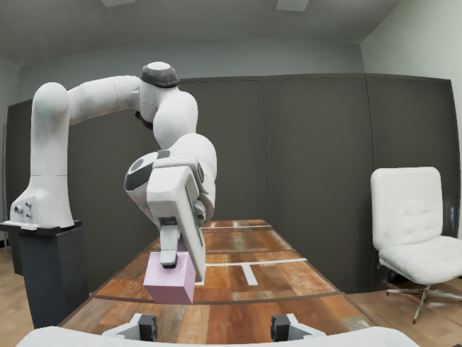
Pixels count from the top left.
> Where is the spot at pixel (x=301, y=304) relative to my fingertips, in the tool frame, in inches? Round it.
The gripper should go 7 in right, 7 in down and 14 in forward.
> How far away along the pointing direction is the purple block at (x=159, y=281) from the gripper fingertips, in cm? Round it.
13 cm in the pointing direction.
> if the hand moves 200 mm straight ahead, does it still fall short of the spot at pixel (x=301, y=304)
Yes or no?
yes
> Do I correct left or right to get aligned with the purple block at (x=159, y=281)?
For the purple block at (x=159, y=281), it's left.
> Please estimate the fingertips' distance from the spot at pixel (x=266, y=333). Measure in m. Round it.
The gap is 0.33 m.
